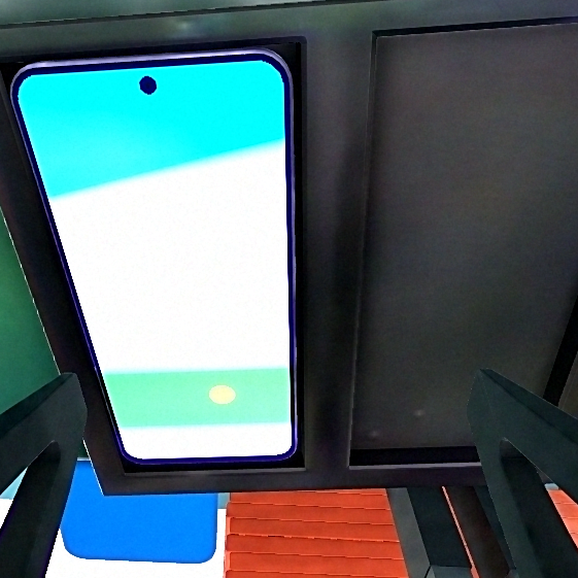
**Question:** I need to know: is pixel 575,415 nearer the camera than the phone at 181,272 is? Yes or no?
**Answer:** No

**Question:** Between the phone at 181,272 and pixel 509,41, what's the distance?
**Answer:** 115 mm

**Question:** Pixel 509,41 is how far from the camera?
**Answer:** 125 mm

